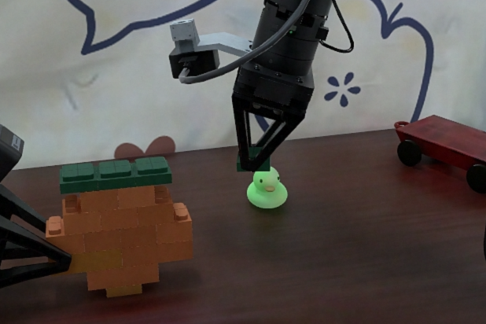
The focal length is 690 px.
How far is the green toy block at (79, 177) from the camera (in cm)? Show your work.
Real span ≈ 3.1 cm
Opposite edges: (59, 180), (96, 176)
Span in pixels = √((96 − 59)² + (180 − 176)²) = 37 px
Depth = focal length × real span ÷ span in pixels = 690 × 3.1 ÷ 37 = 57.8 cm
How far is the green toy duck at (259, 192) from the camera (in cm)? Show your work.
Real span ≈ 4.0 cm
Opposite edges: (248, 198), (280, 182)
Span in pixels = √((280 − 248)² + (198 − 182)²) = 36 px
Depth = focal length × real span ÷ span in pixels = 690 × 4.0 ÷ 36 = 76.7 cm
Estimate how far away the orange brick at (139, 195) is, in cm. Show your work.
Real span ≈ 3.1 cm
Opposite edges: (118, 198), (154, 194)
Span in pixels = √((154 − 118)² + (198 − 194)²) = 36 px
Depth = focal length × real span ÷ span in pixels = 690 × 3.1 ÷ 36 = 59.4 cm
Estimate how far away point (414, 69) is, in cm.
96.2
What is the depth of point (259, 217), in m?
0.745
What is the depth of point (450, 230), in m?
0.705
